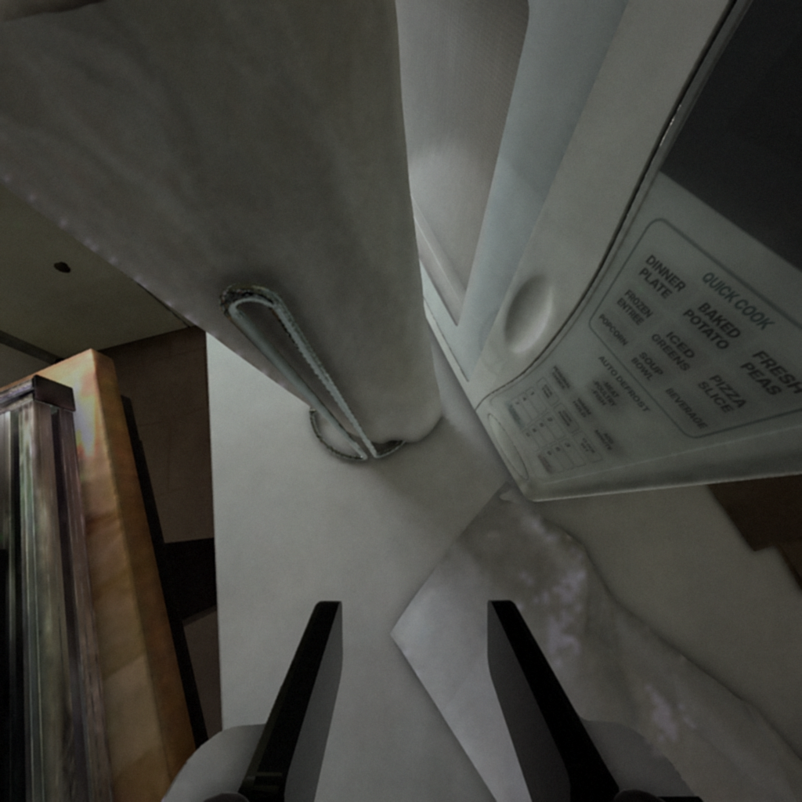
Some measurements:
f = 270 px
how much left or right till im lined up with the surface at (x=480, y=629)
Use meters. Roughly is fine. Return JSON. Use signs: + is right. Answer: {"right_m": 0.06}
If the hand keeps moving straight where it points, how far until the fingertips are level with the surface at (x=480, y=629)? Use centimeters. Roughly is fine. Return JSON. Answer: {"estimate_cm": 13}
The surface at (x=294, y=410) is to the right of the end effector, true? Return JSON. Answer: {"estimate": false}
